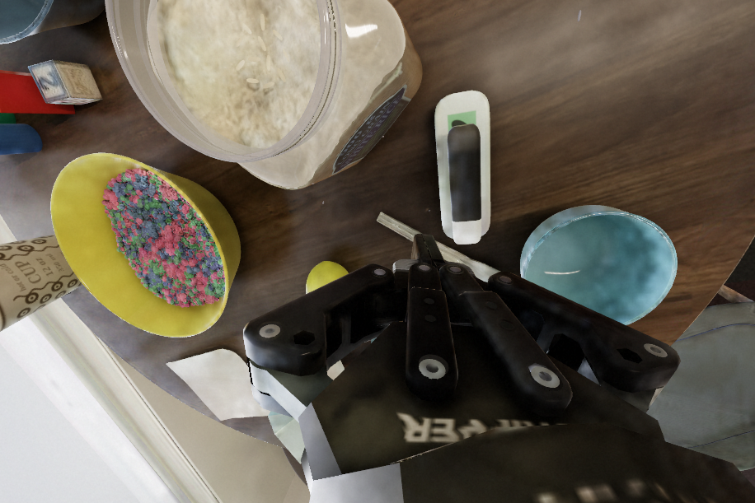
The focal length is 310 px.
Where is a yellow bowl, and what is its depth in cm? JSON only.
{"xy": [92, 234], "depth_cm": 31.0}
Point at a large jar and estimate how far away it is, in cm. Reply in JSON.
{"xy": [386, 55], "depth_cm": 13.2}
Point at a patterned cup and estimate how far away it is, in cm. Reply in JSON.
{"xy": [7, 290], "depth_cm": 28.9}
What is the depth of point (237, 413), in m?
0.451
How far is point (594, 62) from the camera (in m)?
0.212
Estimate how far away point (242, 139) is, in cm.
16.7
